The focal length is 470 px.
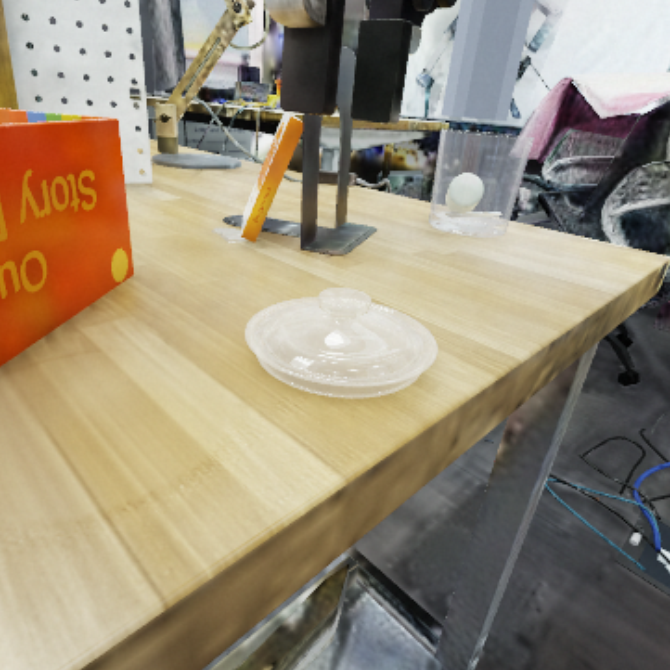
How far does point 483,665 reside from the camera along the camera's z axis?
82.6cm

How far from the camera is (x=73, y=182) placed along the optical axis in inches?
8.99

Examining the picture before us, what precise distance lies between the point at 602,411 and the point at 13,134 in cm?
177.1

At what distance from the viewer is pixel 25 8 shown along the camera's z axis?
18.41 inches

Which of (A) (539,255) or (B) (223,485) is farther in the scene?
(A) (539,255)

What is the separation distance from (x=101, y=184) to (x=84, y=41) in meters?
0.37

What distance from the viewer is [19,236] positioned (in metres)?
0.20

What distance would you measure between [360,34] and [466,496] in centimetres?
116.5

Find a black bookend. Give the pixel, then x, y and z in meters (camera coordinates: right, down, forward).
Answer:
(338,244), at (0.003, -0.080, 0.411)

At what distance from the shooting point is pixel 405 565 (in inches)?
38.92

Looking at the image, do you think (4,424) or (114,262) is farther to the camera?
(114,262)

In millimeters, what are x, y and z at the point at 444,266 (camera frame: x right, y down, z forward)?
(89, -56, 384)

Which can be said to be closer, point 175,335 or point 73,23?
point 175,335

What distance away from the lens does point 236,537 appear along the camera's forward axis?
0.13 m

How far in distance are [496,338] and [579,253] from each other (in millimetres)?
253

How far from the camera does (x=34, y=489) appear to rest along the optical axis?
0.14m

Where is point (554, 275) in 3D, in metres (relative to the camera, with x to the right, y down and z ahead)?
(0.177, -0.048, 0.387)

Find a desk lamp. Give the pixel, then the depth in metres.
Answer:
(167,145), 0.777 metres

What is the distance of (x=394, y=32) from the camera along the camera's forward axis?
0.604 feet
